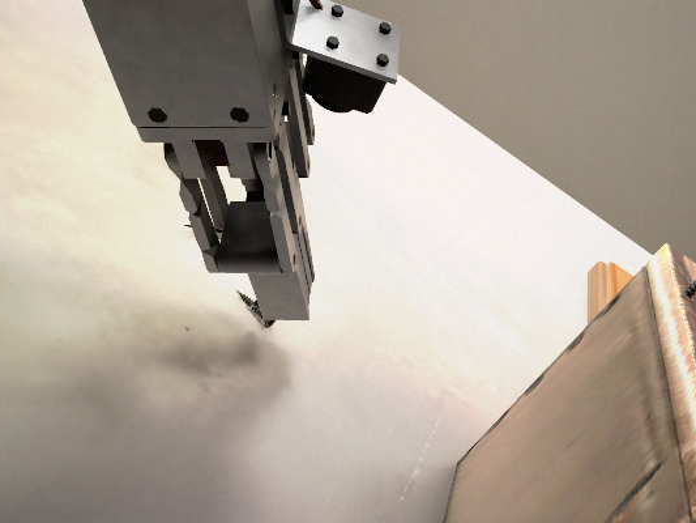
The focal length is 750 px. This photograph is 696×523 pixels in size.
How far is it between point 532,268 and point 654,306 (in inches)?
13.31

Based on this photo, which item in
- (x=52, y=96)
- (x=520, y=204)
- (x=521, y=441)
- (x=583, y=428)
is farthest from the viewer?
(x=520, y=204)

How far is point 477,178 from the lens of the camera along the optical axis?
2.272 feet

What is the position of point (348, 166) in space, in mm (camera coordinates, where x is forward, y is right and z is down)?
(559, 0, -71)

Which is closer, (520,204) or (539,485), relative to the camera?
(539,485)

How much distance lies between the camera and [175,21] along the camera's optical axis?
7.19 inches

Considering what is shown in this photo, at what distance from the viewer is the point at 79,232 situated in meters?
0.346

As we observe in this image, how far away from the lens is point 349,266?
1.477ft

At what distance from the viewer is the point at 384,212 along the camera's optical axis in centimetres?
53.2

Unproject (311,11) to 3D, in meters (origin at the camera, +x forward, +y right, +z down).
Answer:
(0.230, -0.011, -0.077)

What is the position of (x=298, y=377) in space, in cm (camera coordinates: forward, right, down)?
(34.9, -2.3, 5.4)

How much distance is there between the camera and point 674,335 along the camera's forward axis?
233 millimetres

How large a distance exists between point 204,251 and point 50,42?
0.913 ft

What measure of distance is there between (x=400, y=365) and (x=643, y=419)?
19.1 centimetres

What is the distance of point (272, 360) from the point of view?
348 mm

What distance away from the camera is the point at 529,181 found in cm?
77.2

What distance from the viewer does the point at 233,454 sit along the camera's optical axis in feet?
0.965

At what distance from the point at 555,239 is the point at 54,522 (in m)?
0.533

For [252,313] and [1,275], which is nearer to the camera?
[1,275]

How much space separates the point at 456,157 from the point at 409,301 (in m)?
0.287

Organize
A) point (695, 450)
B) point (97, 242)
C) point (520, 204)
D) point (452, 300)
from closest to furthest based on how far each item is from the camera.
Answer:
point (695, 450), point (97, 242), point (452, 300), point (520, 204)

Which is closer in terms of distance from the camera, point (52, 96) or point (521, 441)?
point (521, 441)

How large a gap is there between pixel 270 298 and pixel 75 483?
0.355 ft
